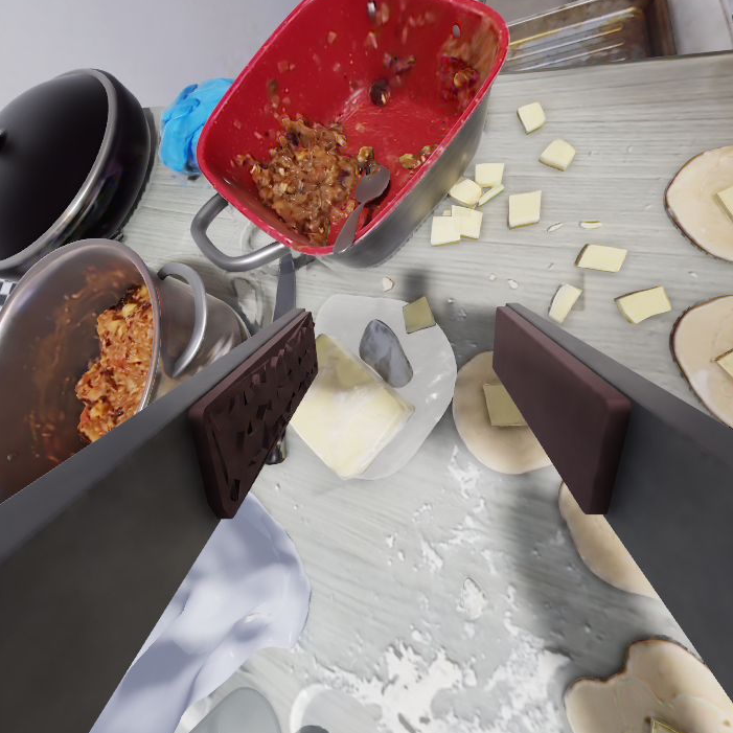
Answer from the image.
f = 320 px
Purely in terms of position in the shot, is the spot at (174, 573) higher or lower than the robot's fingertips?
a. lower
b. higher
a
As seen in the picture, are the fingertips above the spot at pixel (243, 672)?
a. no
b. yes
b
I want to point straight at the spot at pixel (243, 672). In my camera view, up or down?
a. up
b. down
b
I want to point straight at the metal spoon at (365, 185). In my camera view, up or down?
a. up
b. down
a
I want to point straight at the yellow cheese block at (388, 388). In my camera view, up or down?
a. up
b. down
b
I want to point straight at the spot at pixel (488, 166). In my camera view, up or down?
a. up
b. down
a
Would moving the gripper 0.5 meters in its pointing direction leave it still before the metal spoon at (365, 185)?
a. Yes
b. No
b
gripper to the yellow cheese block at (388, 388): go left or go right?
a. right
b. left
b
